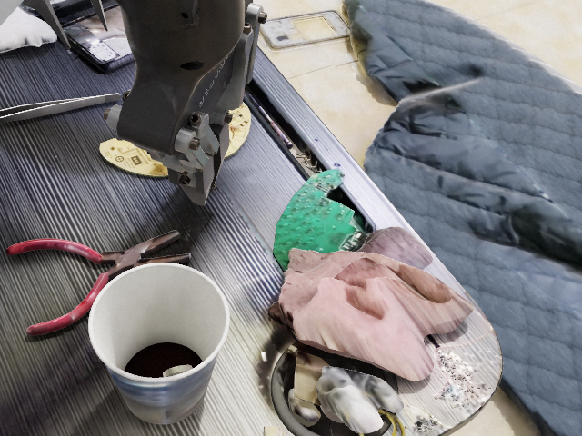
| point-to-point distance the red-handled pliers seen at column 133, row 255–the silver tweezers seen at column 43, row 111 (inches) | 6.9 |
| camera-to-red-handled pliers seen at column 133, row 255 distance (inches) | 21.4 |
| the paper cup seen at column 168, row 308-to-surface at column 302, row 16 depth gap (inches) | 28.6 |
| the pink rag seen at column 314, row 302 camera distance (inches) | 19.5 |
